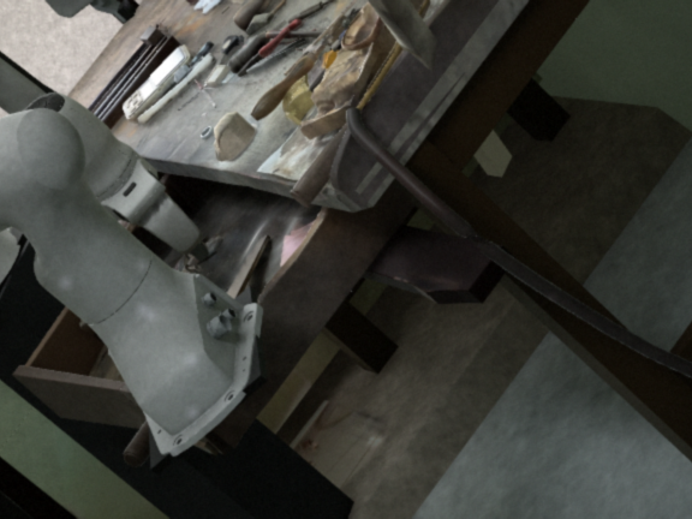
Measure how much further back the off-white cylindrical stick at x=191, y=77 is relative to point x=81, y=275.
Approx. 2.5ft.
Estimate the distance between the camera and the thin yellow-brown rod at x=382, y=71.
Approx. 10.5ft.
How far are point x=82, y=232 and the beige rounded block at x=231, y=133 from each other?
Approx. 1.7ft.
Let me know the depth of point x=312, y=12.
Approx. 12.0ft.
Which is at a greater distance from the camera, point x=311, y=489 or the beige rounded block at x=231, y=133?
Point x=311, y=489.
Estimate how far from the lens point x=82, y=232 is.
Approx. 10.0ft.
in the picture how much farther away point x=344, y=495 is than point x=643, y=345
Approx. 2.9ft.
